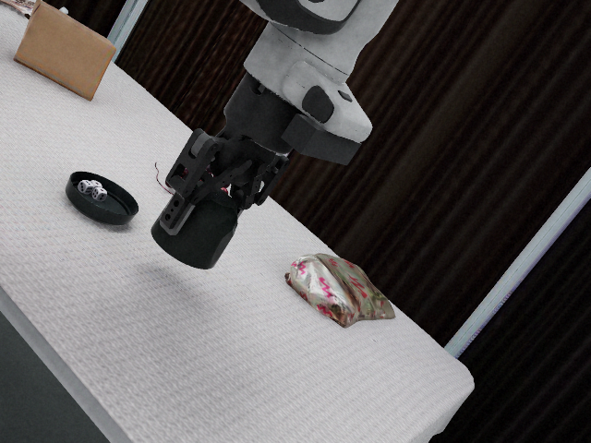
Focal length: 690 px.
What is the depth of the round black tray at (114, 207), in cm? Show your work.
Real size ≈ 7.7 cm
Edge pixels: (67, 183), (134, 216)
Apparent size = √((134 − 67)² + (216 − 183)²) = 75 px
Distance from the camera = focal length × real size / apparent size = 690 × 7.7 / 75 = 70.8 cm
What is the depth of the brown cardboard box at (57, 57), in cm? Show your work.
Real size ≈ 9.5 cm
Edge pixels: (47, 78), (77, 21)
Apparent size = √((77 − 47)² + (78 − 21)²) = 64 px
Distance from the camera = focal length × real size / apparent size = 690 × 9.5 / 64 = 102.4 cm
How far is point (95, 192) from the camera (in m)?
0.762
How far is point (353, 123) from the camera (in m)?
0.593
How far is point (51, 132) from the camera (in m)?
0.862
